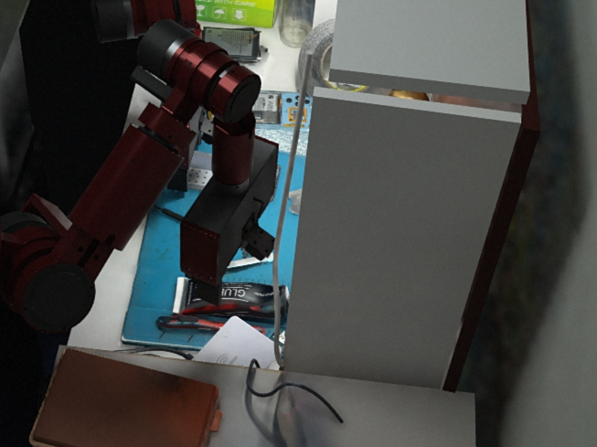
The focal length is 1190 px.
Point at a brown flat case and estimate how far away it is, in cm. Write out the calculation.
Location: (99, 410)
Edges: (45, 394), (207, 437)
Apparent span = sqrt((207 - 45)**2 + (437 - 394)**2) = 168 px
Physical span ~ 18.4 cm
Depth = focal length * physical span / apparent span = 1190 * 18.4 / 168 = 130.3 cm
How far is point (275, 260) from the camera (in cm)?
129.0
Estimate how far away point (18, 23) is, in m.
1.452
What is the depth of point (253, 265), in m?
1.557
